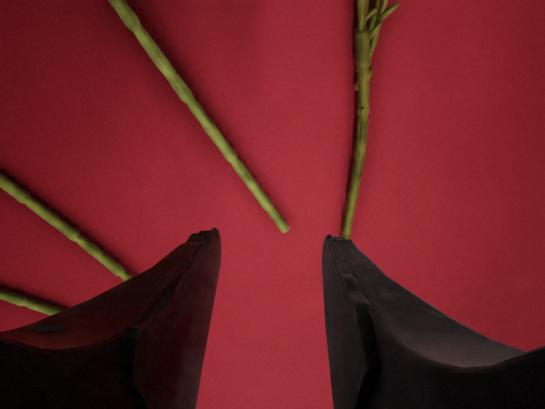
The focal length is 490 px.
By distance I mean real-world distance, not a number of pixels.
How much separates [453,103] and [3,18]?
0.714 feet

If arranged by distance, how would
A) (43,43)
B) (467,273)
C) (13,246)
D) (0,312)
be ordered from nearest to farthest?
(43,43)
(13,246)
(0,312)
(467,273)

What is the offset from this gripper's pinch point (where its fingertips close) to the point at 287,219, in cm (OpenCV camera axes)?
(1.0, 0.1, 14.7)

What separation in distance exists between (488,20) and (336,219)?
129 millimetres

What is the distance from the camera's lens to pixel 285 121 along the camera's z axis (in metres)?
0.253

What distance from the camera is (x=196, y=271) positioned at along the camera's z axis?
0.374 feet

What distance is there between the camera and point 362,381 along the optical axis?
0.273 feet

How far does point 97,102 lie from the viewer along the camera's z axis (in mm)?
237

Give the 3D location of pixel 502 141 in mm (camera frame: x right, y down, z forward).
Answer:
(128, -35, 273)

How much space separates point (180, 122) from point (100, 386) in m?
0.196

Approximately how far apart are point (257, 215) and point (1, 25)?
0.504 feet

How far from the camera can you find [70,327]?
0.240ft

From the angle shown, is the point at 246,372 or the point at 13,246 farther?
the point at 246,372

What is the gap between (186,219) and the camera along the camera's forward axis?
10.94 inches

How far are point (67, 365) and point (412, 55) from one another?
0.228 metres

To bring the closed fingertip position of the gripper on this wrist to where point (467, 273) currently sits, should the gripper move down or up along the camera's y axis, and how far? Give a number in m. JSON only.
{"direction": "down", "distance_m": 0.038}

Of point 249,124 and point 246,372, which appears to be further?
point 246,372

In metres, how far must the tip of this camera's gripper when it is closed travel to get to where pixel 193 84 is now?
0.123

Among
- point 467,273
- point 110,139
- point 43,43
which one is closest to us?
point 43,43

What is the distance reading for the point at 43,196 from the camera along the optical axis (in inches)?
10.24

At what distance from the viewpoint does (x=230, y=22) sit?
22.4 cm

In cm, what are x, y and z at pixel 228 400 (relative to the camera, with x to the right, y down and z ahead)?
(-3.3, 14.6, 36.6)

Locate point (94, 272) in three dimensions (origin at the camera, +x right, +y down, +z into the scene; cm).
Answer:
(-10.5, 4.0, 29.0)

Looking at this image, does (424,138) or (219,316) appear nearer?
(424,138)

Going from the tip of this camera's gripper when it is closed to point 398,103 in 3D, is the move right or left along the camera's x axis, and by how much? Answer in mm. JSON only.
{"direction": "right", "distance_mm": 67}

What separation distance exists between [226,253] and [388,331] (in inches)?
8.78

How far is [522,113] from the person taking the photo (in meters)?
0.265
